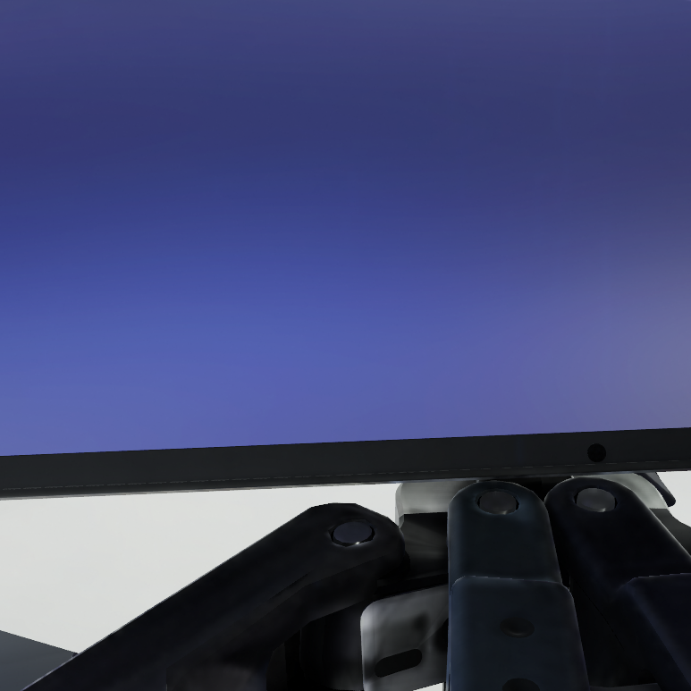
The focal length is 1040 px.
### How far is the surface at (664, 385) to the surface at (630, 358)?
0.006 m

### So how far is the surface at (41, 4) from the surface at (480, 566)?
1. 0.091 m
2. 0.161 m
1

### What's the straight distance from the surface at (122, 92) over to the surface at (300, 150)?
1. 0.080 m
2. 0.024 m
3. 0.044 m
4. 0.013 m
2

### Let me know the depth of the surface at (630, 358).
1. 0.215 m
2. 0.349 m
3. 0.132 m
3

